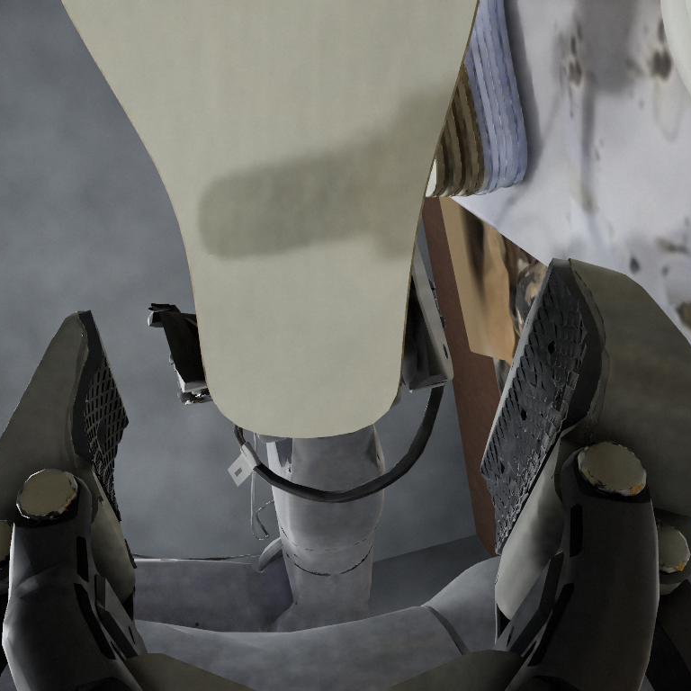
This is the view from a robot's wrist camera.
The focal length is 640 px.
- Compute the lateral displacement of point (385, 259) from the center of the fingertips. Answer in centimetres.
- 1.9 centimetres right
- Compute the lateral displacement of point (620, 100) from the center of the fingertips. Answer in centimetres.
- 13.4 centimetres right
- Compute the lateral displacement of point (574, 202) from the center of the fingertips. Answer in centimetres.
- 14.0 centimetres right
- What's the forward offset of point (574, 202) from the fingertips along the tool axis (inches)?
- 6.7 inches
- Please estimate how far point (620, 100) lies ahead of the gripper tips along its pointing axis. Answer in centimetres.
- 15.6 centimetres
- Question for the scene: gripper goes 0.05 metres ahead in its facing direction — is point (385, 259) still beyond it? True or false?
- False
